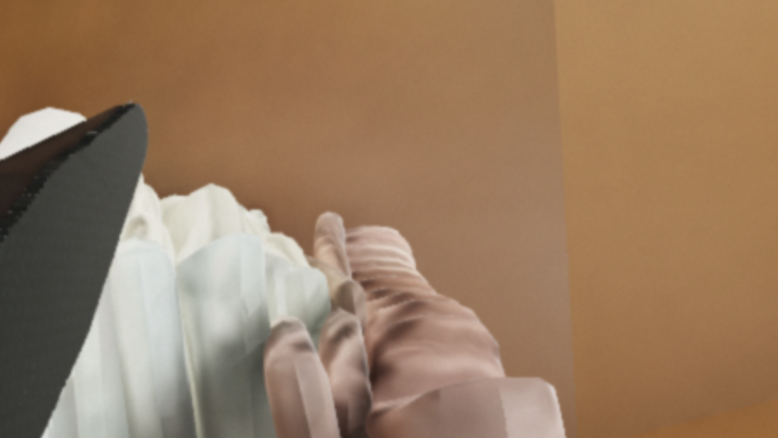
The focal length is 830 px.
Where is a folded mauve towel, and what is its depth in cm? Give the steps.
Position in the image: (317, 393)
Opposite edges: (275, 435), (365, 422)
Size in pixels = √((365 − 275)² + (435 − 422)²) = 91 px
Real size ≈ 3.3 cm
Depth = focal length × real size ÷ size in pixels = 830 × 3.3 ÷ 91 = 30.1 cm
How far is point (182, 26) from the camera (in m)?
0.597
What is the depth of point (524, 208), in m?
0.702
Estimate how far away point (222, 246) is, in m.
0.324
